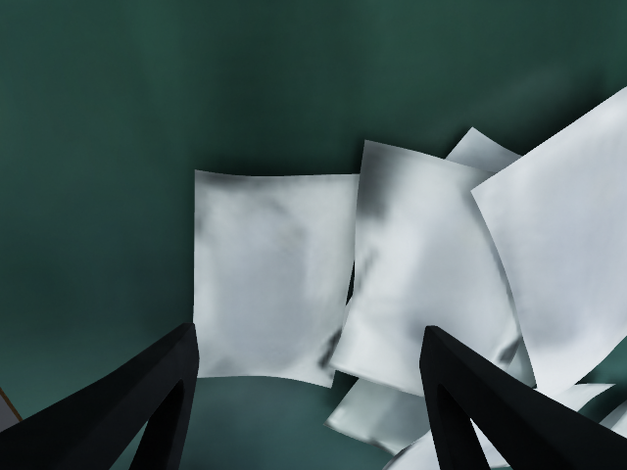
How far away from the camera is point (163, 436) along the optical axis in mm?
94

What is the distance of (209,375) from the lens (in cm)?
16.3

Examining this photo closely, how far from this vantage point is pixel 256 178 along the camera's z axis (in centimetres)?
13.1

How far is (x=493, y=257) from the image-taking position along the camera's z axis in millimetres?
127

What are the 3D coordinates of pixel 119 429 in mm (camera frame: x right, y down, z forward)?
(-32, 32, 68)

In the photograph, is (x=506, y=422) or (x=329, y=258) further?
(x=329, y=258)

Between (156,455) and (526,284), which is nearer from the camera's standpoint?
(156,455)

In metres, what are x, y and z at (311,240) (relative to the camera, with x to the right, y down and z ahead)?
(-0.001, 0.002, 0.137)

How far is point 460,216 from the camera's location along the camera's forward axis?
4.86 inches

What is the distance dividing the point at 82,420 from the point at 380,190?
0.093m

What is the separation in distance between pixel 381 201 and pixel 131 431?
0.087m

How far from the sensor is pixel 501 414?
72mm

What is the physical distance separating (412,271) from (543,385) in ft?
0.220

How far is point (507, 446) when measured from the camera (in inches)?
2.75

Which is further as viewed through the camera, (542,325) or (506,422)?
(542,325)

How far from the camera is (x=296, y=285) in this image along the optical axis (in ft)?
0.468

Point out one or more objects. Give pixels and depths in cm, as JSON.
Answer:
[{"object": "white packet", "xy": [604, 249], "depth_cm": 12.5}]
